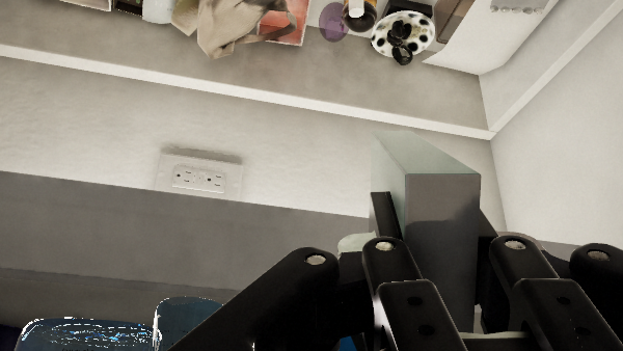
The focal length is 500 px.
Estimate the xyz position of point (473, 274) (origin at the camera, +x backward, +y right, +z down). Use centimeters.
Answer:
(-13.5, 4.4, 2.7)

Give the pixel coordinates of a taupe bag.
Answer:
[221, 19]

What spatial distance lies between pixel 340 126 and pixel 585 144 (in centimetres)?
33.1

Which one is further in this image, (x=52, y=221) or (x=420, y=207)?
(x=52, y=221)

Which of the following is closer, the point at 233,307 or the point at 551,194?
the point at 233,307

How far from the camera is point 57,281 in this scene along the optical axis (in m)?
0.280

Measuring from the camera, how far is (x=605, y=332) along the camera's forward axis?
0.088m

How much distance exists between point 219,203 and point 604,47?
1.749 feet

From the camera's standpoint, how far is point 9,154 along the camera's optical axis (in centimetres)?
61.0

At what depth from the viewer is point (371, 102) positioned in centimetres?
76.5

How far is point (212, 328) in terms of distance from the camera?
0.320ft

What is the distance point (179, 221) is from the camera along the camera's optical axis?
0.975ft

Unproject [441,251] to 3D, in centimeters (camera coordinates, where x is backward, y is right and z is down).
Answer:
(-13.4, 3.5, 2.1)

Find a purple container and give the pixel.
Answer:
[332, 14]

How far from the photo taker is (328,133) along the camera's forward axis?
74.5 cm

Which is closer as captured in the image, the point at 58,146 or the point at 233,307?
the point at 233,307

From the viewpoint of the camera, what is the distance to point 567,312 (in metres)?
0.094

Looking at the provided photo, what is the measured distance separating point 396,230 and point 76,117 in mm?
621

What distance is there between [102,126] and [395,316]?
644 mm
